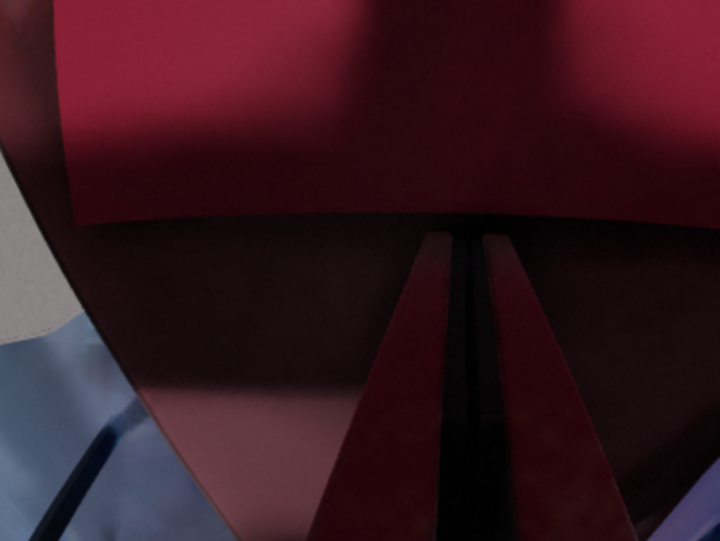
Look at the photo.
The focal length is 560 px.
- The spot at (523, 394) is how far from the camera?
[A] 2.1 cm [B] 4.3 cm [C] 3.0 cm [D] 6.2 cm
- B
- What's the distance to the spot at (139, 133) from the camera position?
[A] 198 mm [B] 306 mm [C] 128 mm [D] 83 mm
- D
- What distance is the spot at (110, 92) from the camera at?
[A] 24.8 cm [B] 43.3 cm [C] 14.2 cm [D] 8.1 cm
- D
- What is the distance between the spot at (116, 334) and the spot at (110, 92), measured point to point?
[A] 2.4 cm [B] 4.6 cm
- B
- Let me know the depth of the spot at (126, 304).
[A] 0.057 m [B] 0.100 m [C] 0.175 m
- B
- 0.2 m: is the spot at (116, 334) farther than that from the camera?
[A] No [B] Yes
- A
